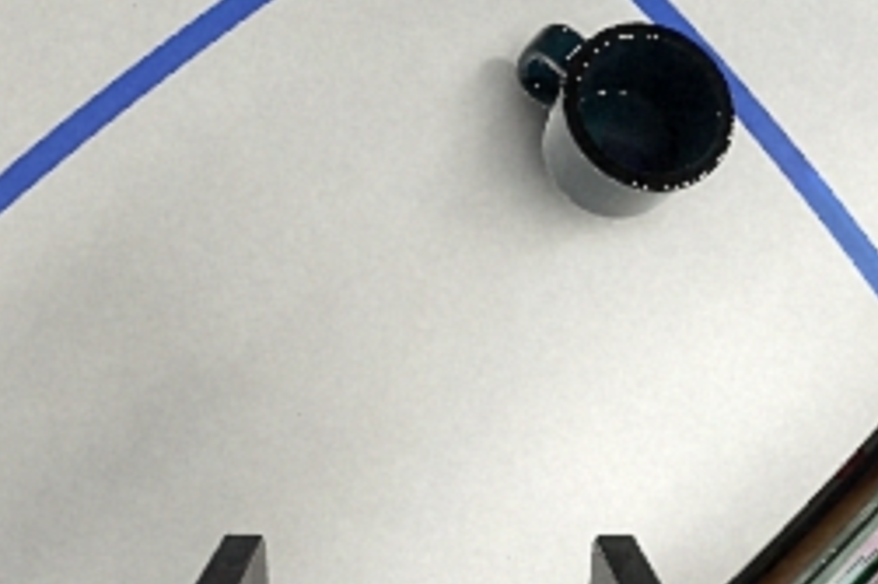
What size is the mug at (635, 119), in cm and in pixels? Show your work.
Actual size ≈ 10.7 cm
Edges: (604, 28), (664, 202)
Size in the image = √((664 − 604)² + (202 − 28)²) = 184 px
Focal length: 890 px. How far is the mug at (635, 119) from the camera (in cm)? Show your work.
Depth = focal length × actual size / size in the image = 890 × 10.7 / 184 = 51.8 cm
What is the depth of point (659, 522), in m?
0.547
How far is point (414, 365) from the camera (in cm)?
55.4
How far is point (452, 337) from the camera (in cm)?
55.8
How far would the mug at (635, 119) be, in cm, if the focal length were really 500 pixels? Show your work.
Depth = focal length × actual size / size in the image = 500 × 10.7 / 184 = 29.1 cm
